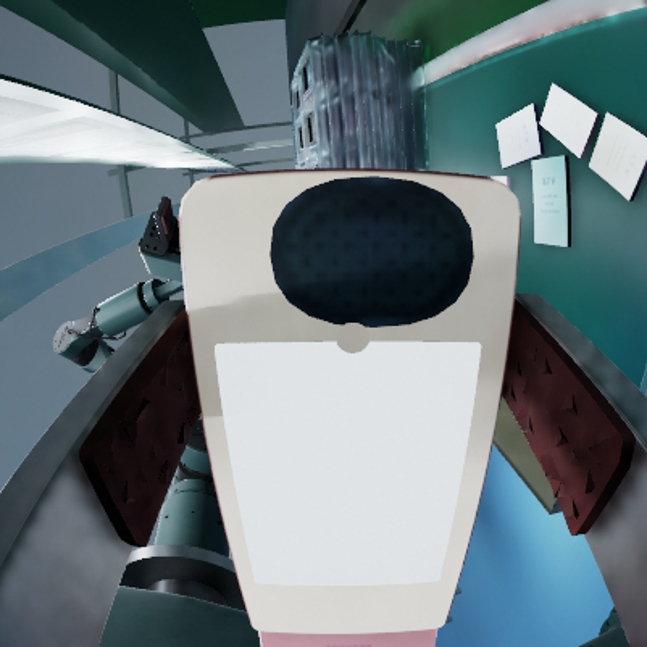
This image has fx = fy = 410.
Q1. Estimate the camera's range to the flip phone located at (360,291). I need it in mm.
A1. 61 mm

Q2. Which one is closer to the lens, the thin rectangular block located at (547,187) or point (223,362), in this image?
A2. point (223,362)

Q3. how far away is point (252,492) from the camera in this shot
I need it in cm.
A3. 7.1 cm

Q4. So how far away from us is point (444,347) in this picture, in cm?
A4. 6.2 cm

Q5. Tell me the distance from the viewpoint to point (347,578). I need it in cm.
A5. 7.7 cm

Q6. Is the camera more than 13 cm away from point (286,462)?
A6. no

